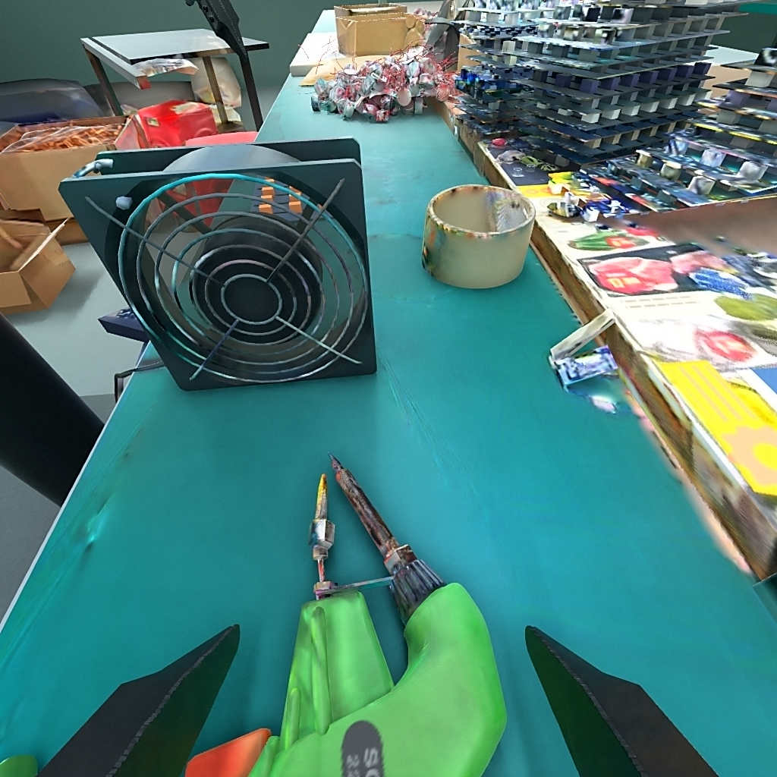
* **side shift to align with the round container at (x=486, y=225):** right: 9 centimeters
* **gripper tip distance to the black square fan at (x=273, y=294):** 15 centimeters
* **the round container ahead of fingertips along the approach axis:** 21 centimeters
* **gripper-closest of pixel (x=87, y=717) and pixel (x=368, y=208):** pixel (x=87, y=717)
* **lateral correction for pixel (x=424, y=538):** right
* **Tool tip up/down in camera frame to the round container:** up
* **jaw tips to pixel (x=424, y=538) forward along the approach axis:** 5 centimeters
